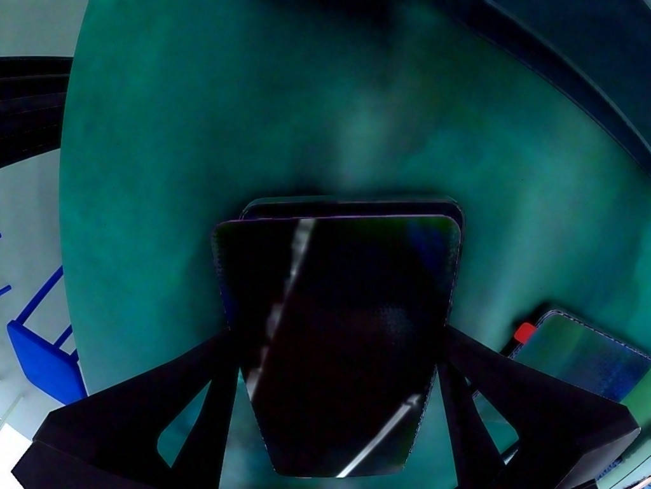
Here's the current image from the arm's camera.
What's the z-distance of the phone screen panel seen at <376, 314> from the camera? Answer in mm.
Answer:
103 mm
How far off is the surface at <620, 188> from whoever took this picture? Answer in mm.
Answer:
99 mm
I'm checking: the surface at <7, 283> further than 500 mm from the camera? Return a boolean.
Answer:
True
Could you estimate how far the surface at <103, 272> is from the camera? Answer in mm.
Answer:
125 mm
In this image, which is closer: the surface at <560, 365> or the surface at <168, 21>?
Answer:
The surface at <168, 21>
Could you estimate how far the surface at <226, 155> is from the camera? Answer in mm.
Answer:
102 mm
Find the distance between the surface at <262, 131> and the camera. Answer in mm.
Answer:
99 mm
